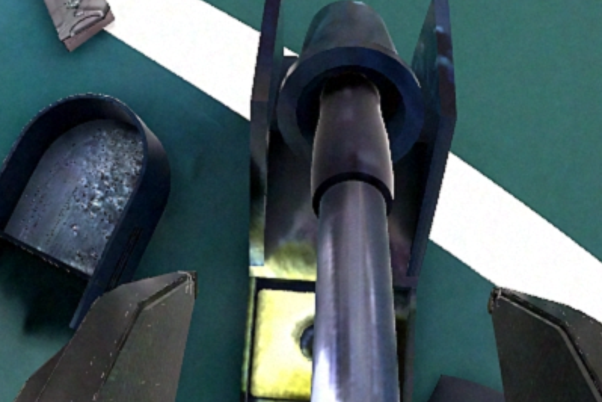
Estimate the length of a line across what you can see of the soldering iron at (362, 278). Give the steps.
Physical size ≈ 1.6 cm
Endpoints: (315, 278), (391, 278)
Size in pixels = 391 - 315 = 76 px
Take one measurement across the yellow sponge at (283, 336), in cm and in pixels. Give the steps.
Physical size ≈ 4.8 cm
Endpoints: (280, 398), (286, 292)
Size in pixels = sqrt((286 - 280)^2 + (398 - 292)^2) = 106 px
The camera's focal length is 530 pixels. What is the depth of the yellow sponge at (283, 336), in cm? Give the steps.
Distance = focal length * physical size / size in pixels = 530 * 4.8 / 106 = 24.0 cm
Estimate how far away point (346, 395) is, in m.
0.083
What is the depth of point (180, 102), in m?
0.273
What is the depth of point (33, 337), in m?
0.237
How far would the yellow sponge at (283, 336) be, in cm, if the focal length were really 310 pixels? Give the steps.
Distance = focal length * physical size / size in pixels = 310 * 4.8 / 106 = 14.0 cm
